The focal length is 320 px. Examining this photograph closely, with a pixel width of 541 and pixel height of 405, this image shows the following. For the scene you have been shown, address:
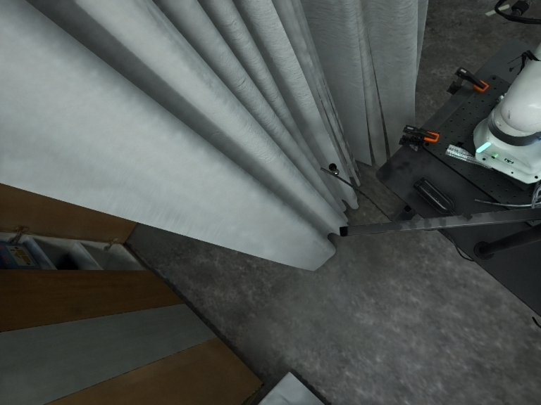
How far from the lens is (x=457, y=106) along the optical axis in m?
1.028

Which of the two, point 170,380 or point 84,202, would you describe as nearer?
point 84,202

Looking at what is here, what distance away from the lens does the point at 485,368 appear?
5.122ft

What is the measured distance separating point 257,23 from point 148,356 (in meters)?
1.367

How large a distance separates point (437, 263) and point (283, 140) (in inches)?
52.43

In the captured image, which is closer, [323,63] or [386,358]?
[323,63]

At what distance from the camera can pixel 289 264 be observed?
4.639 feet

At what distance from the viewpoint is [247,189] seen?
76.1 cm

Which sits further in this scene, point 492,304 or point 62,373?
point 492,304

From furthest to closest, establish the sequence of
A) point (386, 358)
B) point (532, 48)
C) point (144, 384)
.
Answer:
point (386, 358), point (144, 384), point (532, 48)

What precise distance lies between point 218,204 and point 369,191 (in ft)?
4.404

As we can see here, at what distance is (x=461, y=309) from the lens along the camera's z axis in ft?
5.379

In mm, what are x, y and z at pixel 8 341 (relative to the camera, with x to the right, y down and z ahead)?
(-843, 448, 1033)

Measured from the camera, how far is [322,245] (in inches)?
61.04

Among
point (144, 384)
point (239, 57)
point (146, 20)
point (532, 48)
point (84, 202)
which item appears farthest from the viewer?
point (144, 384)

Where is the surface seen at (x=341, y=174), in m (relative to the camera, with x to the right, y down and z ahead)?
(0.291, -0.113, 1.305)

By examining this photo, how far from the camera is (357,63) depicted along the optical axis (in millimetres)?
1008

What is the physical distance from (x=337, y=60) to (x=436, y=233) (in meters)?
1.163

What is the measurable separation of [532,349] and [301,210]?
131.2cm

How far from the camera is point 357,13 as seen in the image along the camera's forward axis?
0.833 metres

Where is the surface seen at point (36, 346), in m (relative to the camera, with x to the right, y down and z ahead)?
(-0.788, 0.486, 1.081)

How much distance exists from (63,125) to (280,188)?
71.7cm

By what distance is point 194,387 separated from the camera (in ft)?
4.529
